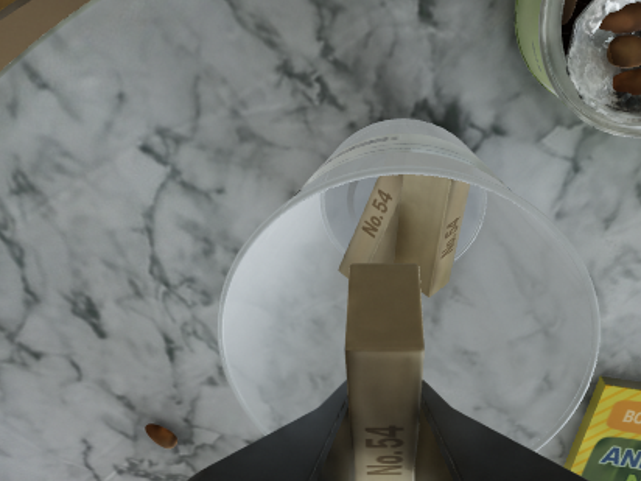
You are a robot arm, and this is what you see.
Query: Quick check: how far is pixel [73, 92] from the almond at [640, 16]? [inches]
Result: 9.8 in
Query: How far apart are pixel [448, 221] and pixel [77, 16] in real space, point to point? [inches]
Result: 7.5 in
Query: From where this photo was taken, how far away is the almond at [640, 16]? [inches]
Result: 8.6 in
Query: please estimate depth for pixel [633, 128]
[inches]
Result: 8.9 in
